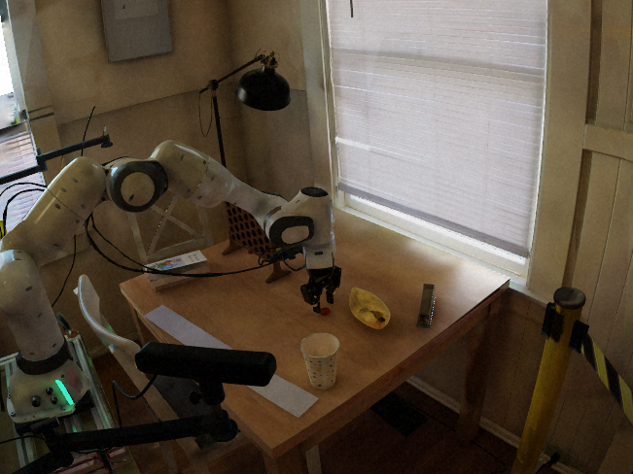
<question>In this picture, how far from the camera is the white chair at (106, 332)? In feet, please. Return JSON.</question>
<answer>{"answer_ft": 3.6}</answer>
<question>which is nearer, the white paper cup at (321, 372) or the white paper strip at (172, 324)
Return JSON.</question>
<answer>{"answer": "white paper cup"}</answer>
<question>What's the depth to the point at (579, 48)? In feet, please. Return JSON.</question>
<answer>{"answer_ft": 3.5}</answer>
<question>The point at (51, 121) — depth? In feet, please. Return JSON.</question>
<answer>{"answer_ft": 6.3}</answer>
